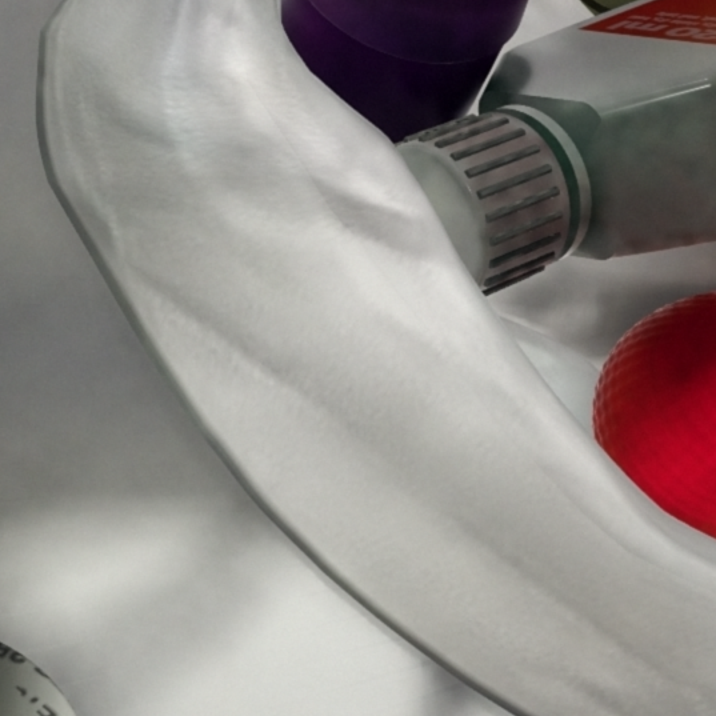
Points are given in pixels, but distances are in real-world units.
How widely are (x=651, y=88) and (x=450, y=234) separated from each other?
0.146ft

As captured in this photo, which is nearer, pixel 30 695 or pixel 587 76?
pixel 30 695

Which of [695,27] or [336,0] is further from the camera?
[695,27]

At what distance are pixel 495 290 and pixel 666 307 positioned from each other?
0.03 meters

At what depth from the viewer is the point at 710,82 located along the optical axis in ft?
1.44

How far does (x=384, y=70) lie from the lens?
0.45 m

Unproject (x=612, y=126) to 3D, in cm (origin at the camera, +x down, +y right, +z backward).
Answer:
(-4.1, 4.5, -44.0)

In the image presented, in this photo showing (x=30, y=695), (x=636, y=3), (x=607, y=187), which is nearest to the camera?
(x=30, y=695)

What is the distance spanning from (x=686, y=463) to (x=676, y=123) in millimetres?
63

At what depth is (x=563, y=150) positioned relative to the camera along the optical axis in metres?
0.44

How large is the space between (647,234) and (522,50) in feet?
0.17

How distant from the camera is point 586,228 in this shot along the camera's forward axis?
0.45 m

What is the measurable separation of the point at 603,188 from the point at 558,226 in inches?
0.48

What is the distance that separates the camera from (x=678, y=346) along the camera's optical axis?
0.42 meters

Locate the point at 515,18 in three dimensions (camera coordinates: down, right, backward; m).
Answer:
(-0.061, 0.028, -0.451)

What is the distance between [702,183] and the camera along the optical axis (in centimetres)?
44.5

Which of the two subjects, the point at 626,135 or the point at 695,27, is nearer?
the point at 626,135

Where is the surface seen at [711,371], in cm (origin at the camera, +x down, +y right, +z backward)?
(0.2, 5.8, -41.6)

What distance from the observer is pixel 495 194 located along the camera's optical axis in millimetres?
429

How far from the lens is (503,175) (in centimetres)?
43.2

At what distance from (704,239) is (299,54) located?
0.08 meters

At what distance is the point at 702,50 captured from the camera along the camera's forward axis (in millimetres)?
455

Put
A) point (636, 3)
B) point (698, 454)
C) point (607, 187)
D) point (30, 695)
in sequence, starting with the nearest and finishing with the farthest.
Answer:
point (30, 695)
point (698, 454)
point (607, 187)
point (636, 3)
